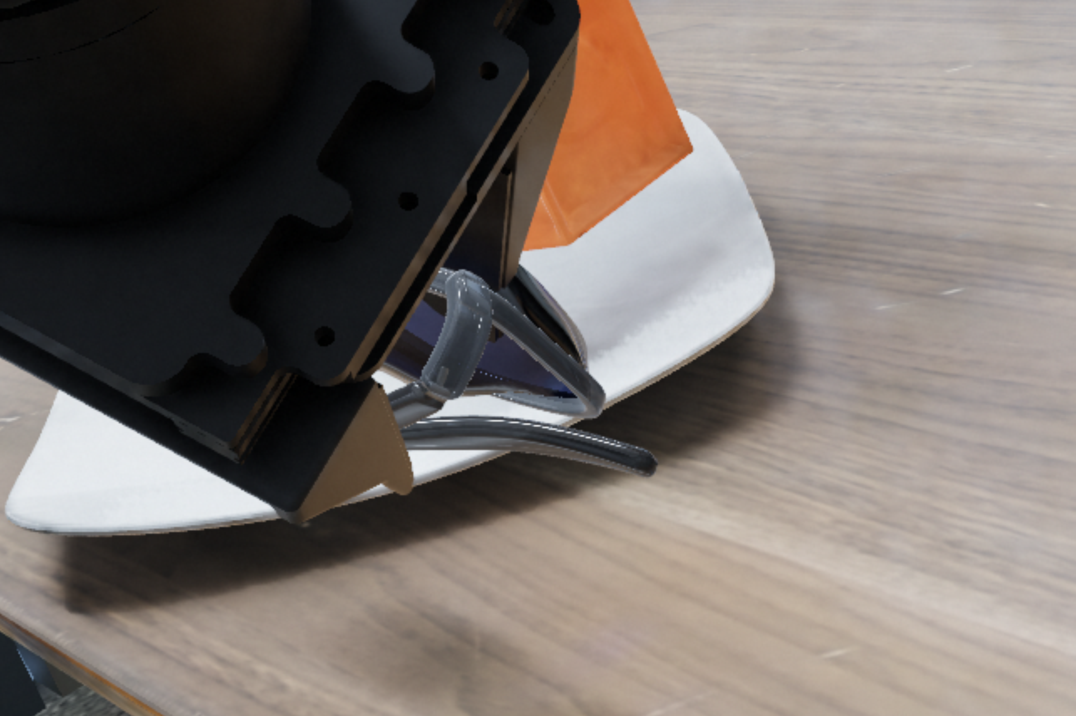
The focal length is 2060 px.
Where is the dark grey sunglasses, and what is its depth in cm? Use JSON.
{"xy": [454, 343], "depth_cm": 31.1}
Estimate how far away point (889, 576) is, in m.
0.426
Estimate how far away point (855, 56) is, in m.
0.742
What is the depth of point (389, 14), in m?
0.252
